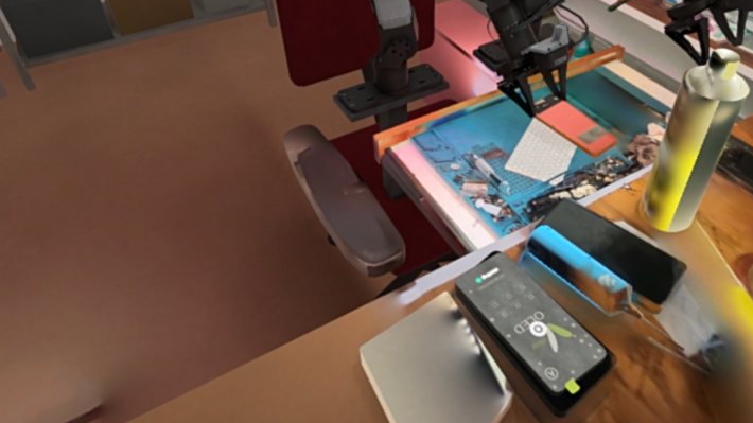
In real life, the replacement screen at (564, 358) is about 16.1 cm long.
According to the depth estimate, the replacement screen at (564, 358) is 57.6 cm from the camera.
